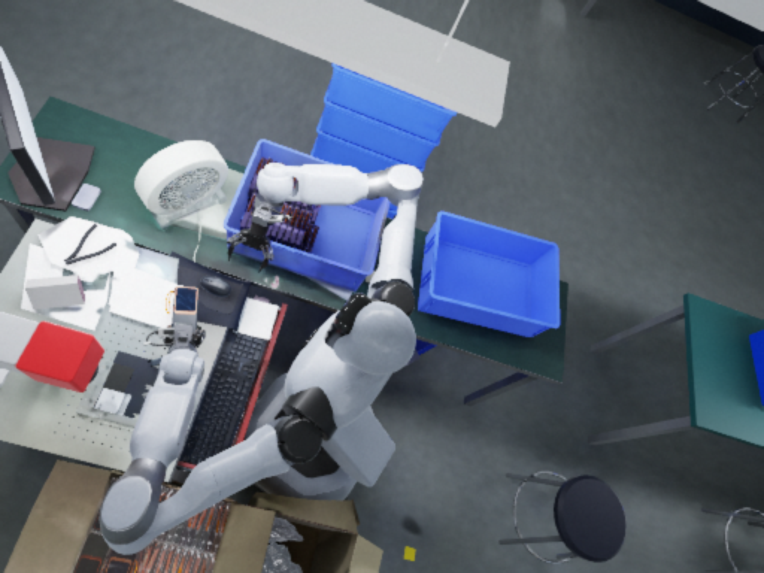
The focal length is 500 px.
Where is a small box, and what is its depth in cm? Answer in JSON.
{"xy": [69, 291], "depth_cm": 145.3}
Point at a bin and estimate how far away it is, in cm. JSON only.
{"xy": [524, 275], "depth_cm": 204.5}
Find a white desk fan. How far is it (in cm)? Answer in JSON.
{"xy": [157, 182], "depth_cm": 150.2}
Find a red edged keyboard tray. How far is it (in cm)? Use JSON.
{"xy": [240, 434], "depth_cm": 153.3}
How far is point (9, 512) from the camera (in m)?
1.894
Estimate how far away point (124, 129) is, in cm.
181.4
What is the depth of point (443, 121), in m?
2.040
